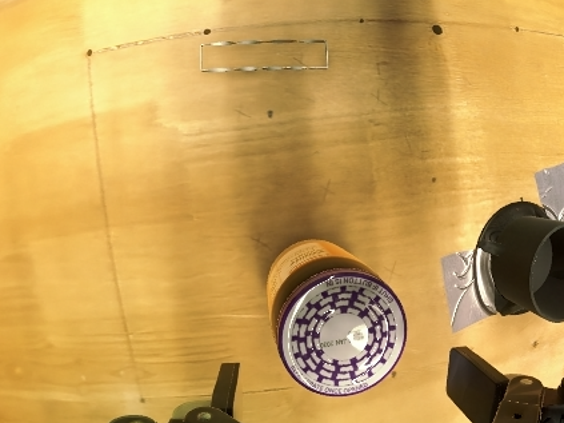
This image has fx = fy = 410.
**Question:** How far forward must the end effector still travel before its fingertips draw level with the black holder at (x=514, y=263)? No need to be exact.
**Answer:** ~0.12 m.

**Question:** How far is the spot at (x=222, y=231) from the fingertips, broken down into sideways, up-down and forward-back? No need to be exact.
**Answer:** Left: 0.06 m, then up: 0.04 m, then forward: 0.16 m.

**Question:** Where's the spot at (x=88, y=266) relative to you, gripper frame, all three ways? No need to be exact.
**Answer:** Left: 0.18 m, then up: 0.01 m, then forward: 0.16 m.

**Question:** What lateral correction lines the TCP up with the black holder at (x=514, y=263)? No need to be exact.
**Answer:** Right: 0.17 m.

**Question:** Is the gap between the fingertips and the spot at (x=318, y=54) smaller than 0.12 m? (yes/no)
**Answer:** No.

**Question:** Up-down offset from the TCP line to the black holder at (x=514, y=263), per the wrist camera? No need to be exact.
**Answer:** Up: 0.02 m.

